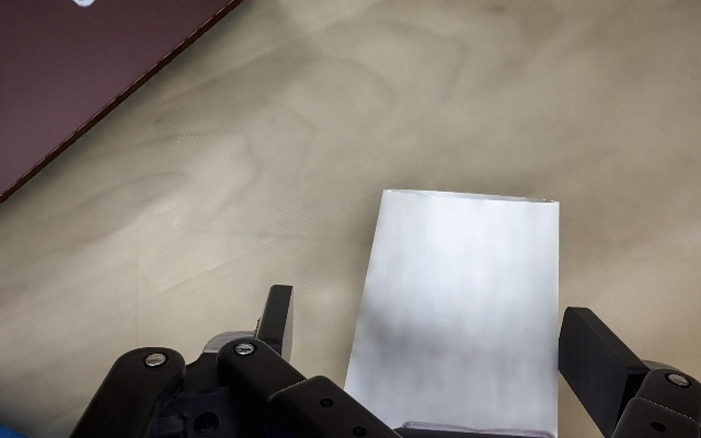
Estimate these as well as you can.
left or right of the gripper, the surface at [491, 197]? right
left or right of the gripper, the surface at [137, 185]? left
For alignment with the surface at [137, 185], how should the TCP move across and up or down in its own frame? 9.7 centimetres left, then 4.0 centimetres up
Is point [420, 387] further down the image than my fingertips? yes
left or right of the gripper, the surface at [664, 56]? right
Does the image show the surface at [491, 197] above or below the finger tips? above
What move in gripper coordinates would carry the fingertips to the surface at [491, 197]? 2.6 centimetres right, then 3.4 centimetres up, then 1.8 centimetres forward
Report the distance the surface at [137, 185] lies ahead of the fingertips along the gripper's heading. 0.8 centimetres
